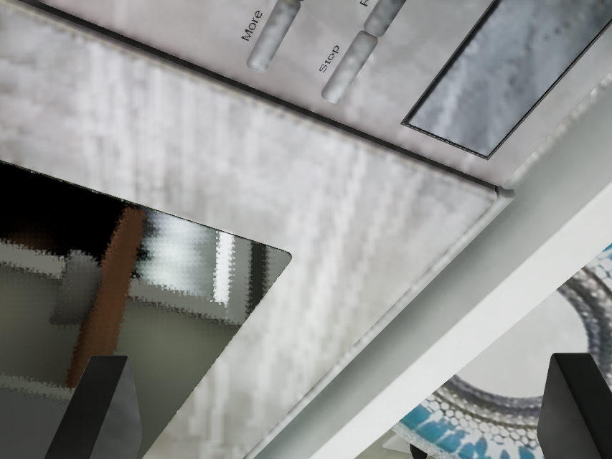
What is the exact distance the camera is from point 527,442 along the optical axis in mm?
802

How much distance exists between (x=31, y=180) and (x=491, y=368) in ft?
2.162

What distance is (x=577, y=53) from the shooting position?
18.0cm

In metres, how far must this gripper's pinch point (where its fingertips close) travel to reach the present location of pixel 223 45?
0.085

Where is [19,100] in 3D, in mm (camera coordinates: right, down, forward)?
(-75, -34, 186)

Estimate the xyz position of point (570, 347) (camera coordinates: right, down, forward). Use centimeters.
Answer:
(27.1, 12.1, 72.0)

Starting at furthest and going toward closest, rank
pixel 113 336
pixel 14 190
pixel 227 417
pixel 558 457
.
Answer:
pixel 227 417 > pixel 113 336 > pixel 14 190 > pixel 558 457

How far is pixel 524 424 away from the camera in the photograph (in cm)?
79.3

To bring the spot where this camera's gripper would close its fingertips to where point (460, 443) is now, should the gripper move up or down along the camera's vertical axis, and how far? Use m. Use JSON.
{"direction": "down", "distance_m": 0.231}

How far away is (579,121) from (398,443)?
958 millimetres

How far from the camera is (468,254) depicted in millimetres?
256

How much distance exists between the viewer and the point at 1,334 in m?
0.263

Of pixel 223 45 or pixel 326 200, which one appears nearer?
pixel 223 45

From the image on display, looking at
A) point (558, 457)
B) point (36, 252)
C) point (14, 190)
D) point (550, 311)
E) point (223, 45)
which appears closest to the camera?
point (558, 457)

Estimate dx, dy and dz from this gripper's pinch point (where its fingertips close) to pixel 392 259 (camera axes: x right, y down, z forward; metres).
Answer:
(0.022, -0.017, 0.091)

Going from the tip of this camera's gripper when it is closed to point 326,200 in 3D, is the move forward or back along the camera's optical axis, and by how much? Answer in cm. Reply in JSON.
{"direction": "forward", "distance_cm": 7.0}

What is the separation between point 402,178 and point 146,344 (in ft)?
0.404

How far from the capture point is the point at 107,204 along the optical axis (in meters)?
0.214

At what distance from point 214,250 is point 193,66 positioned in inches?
2.65

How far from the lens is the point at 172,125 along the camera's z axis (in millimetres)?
193

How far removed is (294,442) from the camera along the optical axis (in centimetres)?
34.7

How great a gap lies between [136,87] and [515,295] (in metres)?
0.140

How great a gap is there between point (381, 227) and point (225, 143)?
5.8 centimetres

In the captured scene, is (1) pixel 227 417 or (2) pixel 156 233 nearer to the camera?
(2) pixel 156 233

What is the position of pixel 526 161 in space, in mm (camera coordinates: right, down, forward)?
(66, -21, 210)

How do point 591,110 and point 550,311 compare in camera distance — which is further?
point 550,311

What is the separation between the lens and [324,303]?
25.3 centimetres
